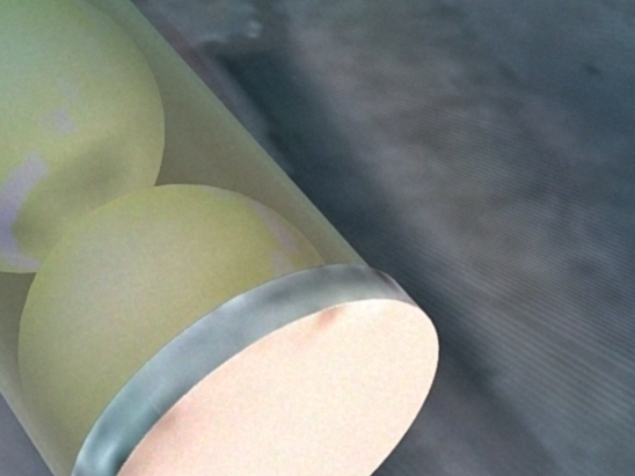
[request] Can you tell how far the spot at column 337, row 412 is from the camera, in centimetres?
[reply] 25.6 centimeters
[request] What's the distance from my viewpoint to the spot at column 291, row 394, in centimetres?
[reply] 24.1 centimeters
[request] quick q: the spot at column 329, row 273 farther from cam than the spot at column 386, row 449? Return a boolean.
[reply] false
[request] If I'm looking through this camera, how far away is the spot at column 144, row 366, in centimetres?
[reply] 22.5 centimeters
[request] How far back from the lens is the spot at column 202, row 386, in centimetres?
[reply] 22.1 centimeters
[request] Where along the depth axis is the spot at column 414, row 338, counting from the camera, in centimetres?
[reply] 25.4 centimeters
